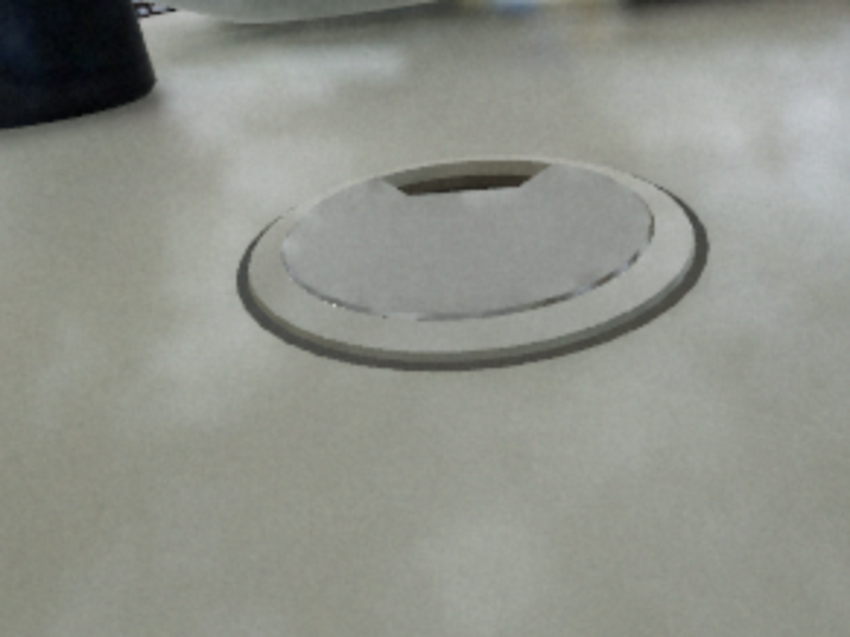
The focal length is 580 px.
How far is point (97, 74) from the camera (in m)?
0.203
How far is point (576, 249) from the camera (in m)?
0.071
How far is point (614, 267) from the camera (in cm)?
6.6
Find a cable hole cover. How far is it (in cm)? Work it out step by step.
Pixel: (495, 258)
Edges: (283, 257), (653, 232)
Apparent size = √((653 - 283)² + (257 - 232)²) = 371 px
Physical size ≈ 4.8 cm
Distance from the camera = focal length · physical size / apparent size = 580 · 4.8 / 371 = 7.5 cm
